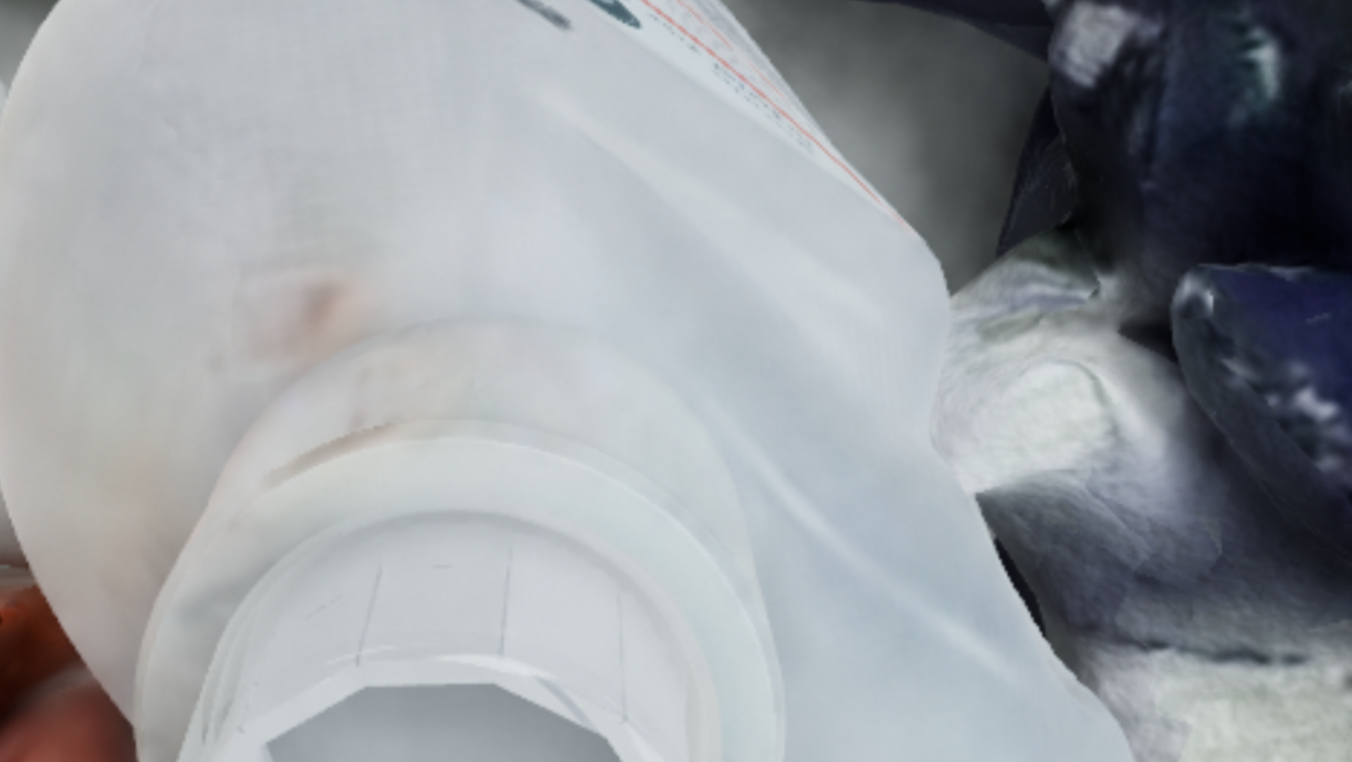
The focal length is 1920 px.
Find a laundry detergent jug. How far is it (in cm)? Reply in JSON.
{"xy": [302, 224], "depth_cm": 20.0}
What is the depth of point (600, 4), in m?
0.253
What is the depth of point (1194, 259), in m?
0.339
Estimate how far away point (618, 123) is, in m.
0.219
